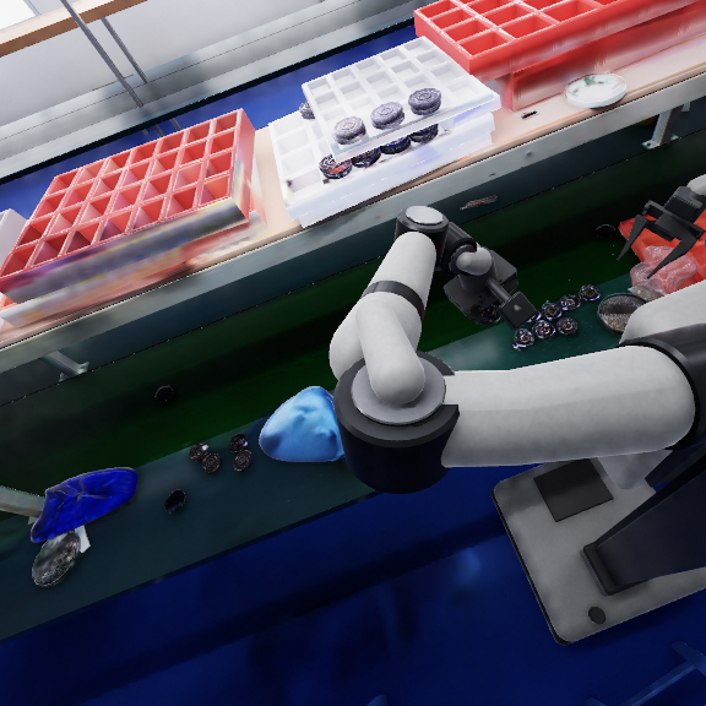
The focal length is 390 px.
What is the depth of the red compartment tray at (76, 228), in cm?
62.1
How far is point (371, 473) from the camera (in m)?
0.260
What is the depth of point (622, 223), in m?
1.080
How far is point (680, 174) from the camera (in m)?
1.181
